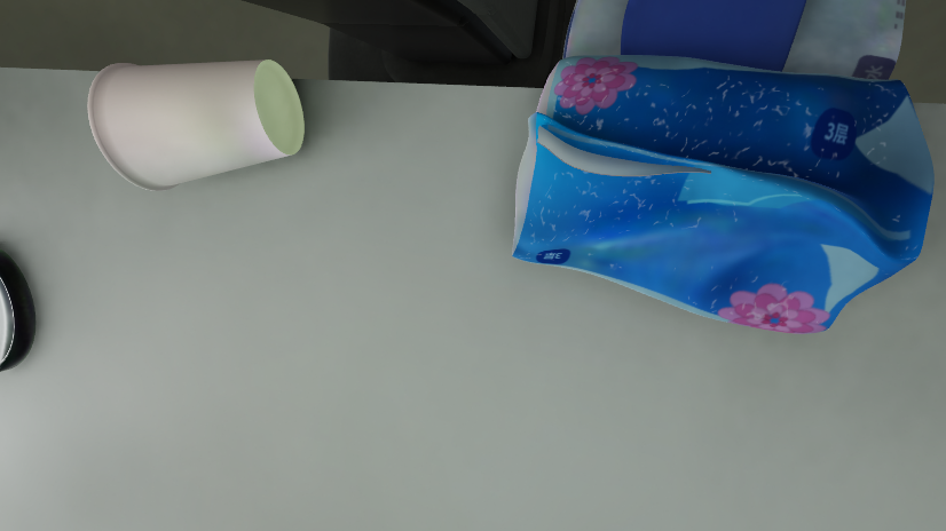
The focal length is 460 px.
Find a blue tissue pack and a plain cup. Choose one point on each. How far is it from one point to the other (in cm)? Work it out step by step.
Blue tissue pack: at (780, 166), depth ≈ 18.0 cm
Plain cup: at (250, 109), depth ≈ 23.6 cm
Offset across the image ≈ 23.6 cm
Depth offset = 23.6 - 18.0 = 5.6 cm
Distance = √(offset across the image² + depth offset²) = √(23.6² + 5.6²) = 24.3 cm
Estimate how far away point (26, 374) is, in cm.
36.5
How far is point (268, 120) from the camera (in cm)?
25.7
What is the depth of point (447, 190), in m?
0.27
